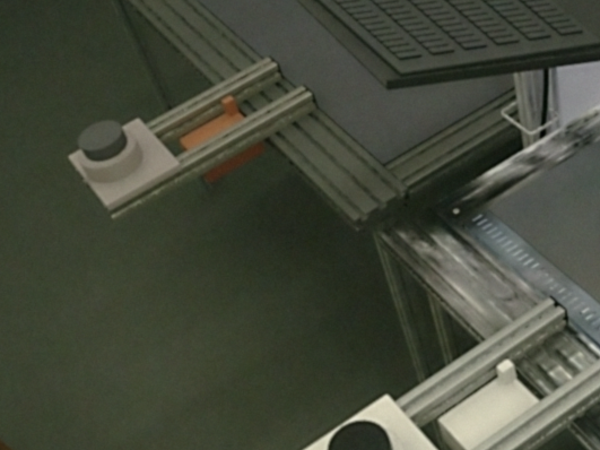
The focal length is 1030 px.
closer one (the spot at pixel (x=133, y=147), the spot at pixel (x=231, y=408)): the spot at pixel (x=133, y=147)
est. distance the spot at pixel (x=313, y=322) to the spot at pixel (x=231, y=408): 0.3 meters
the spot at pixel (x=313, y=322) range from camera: 2.3 meters
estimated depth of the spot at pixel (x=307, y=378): 2.2 meters
